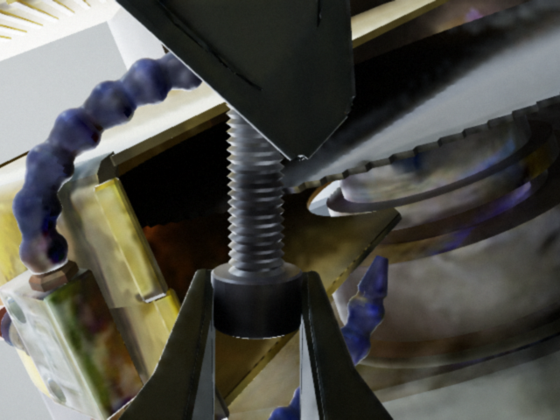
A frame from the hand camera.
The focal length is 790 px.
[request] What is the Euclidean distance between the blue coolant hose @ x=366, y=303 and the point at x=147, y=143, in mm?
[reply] The distance is about 113 mm.
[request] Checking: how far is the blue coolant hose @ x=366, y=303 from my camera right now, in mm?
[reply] Roughly 323 mm.
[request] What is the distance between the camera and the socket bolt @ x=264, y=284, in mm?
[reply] 130 mm from the camera.
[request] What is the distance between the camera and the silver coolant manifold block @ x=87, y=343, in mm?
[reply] 265 mm from the camera.
